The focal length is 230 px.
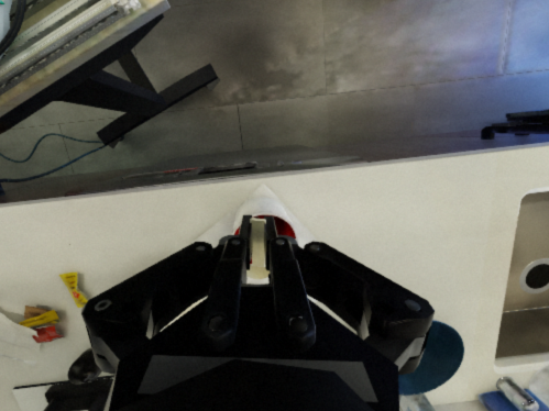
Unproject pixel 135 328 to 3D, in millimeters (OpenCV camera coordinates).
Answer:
(-49, 42, 81)

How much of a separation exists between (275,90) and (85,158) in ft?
3.49

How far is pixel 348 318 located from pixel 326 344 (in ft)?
0.14

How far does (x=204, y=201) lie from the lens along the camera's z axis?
40.6 cm

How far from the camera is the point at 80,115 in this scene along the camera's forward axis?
1074 millimetres

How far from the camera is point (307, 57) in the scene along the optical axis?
111.0cm

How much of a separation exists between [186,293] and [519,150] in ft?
1.94

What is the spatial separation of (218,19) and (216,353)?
4.432 feet

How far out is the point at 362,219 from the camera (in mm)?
448

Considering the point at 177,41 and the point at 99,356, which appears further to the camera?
the point at 177,41

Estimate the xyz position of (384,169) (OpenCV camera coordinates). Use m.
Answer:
(0.192, -0.067, 0.423)

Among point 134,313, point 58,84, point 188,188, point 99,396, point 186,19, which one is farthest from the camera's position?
point 186,19

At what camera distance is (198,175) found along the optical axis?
0.46 meters

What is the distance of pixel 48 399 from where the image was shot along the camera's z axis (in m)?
0.48

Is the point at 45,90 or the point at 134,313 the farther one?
the point at 45,90

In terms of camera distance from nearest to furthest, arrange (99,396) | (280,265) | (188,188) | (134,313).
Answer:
(134,313), (280,265), (188,188), (99,396)

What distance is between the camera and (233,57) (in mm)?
1073

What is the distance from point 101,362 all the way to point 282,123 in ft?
4.00

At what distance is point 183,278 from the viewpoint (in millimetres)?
121

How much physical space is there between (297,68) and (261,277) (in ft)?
3.77

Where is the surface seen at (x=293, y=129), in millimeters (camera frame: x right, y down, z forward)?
(92, -414, 1209)

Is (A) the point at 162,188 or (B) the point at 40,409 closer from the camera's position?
(A) the point at 162,188

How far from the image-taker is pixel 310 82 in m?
1.15
